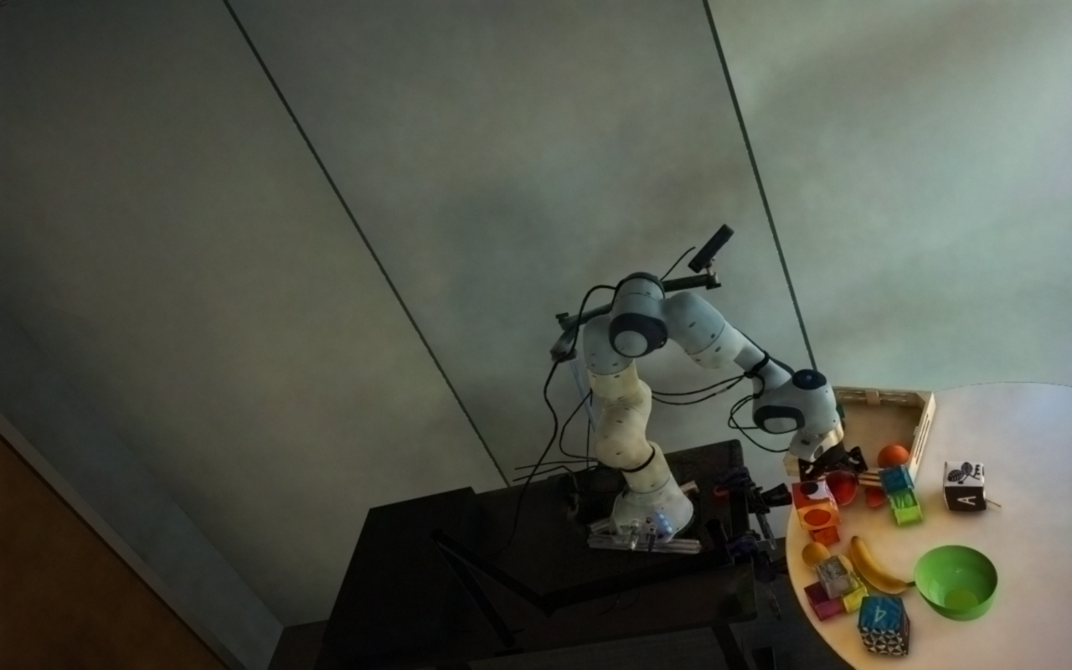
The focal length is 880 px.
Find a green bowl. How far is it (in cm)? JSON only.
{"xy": [964, 577], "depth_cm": 180.7}
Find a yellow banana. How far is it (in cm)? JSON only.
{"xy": [865, 568], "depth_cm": 189.3}
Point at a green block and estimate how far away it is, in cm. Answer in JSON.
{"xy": [910, 506], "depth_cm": 194.9}
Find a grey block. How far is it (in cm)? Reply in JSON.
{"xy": [834, 569], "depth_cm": 183.2}
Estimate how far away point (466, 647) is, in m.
2.25
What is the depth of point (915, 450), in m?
2.07
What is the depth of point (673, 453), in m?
2.52
